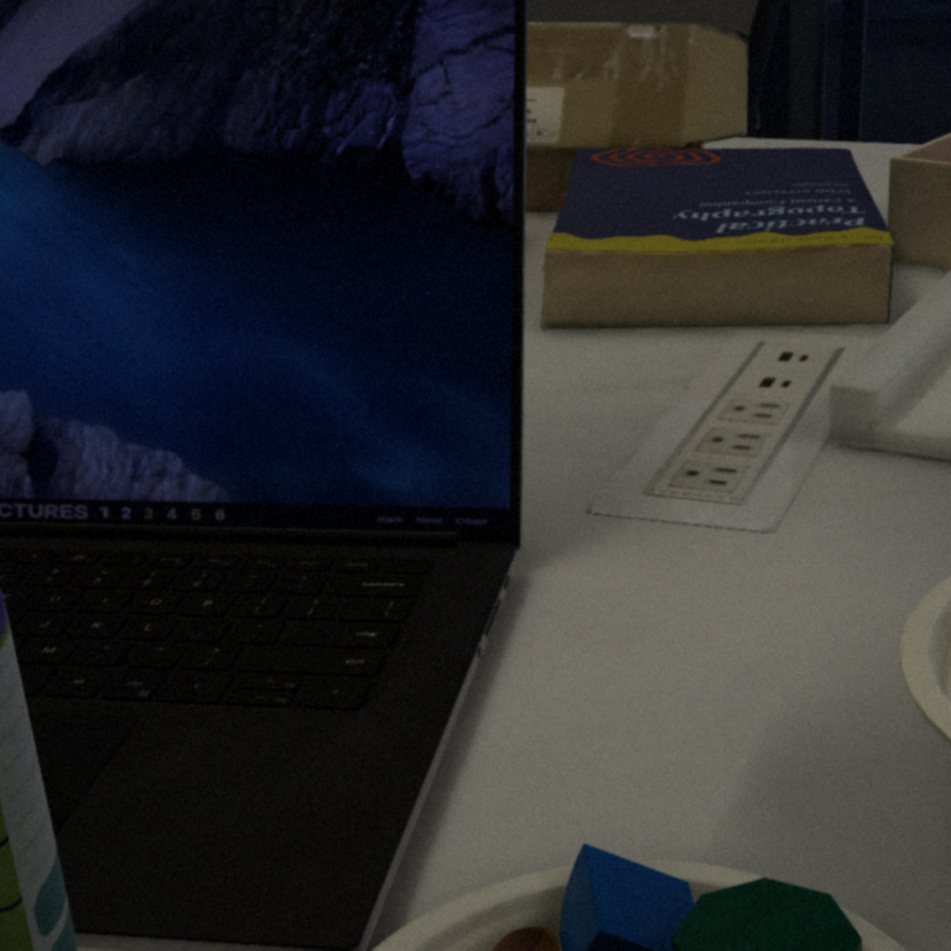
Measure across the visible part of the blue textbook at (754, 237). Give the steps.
Real span ≈ 18.1 cm
Opposite edges: (548, 239), (891, 237)
Span in pixels = √((891 - 548)² + (239 - 237)²) = 343 px
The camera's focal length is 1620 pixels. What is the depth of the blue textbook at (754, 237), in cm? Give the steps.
Depth = focal length · real span / span in pixels = 1620 · 18.1 / 343 = 85.5 cm
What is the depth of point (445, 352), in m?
0.60
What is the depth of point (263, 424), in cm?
61.7
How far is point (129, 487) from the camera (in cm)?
62.7
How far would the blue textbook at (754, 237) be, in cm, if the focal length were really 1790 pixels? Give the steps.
Depth = focal length · real span / span in pixels = 1790 · 18.1 / 343 = 94.5 cm
